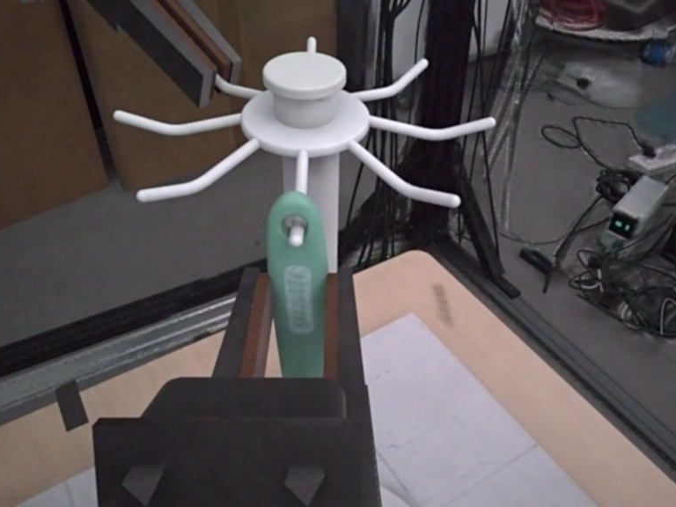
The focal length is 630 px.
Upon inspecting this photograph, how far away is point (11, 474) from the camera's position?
0.570 meters

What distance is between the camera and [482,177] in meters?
1.952

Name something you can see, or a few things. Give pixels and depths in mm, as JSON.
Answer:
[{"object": "white hanging stand", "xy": [293, 99], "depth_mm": 176}]

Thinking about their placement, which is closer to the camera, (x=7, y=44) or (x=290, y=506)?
(x=290, y=506)

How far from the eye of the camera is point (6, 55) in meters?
1.530

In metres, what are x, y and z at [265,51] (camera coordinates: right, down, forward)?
(-0.214, -0.596, 1.848)

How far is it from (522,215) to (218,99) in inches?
37.67

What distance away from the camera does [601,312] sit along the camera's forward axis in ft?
5.034

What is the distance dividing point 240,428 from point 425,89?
1.475 meters

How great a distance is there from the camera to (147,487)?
0.202ft

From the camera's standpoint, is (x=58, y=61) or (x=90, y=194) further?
(x=90, y=194)

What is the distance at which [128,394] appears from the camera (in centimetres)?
63.4

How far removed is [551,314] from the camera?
1528 millimetres

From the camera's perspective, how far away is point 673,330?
1.441 meters

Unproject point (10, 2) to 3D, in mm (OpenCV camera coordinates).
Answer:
(-770, -590, 1473)

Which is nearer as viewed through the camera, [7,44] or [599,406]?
[599,406]

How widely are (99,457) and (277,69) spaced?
0.140 m

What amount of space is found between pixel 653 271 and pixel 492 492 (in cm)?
131.6
